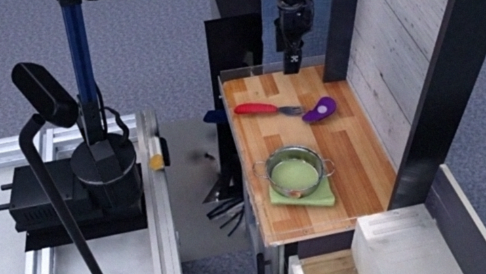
Quick check: width of the silver metal container? In inches, please. Answer in JSON. -> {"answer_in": 3.7}
what depth is the purple toy eggplant at
In inches, please. Answer in JSON. -> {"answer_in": 36.8}
What's the camera depth reading for the fork? In inches, please. Answer in JSON. -> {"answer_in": 37.1}
the depth at the silver metal container? In inches, please. Answer in JSON. -> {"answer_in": 33.4}
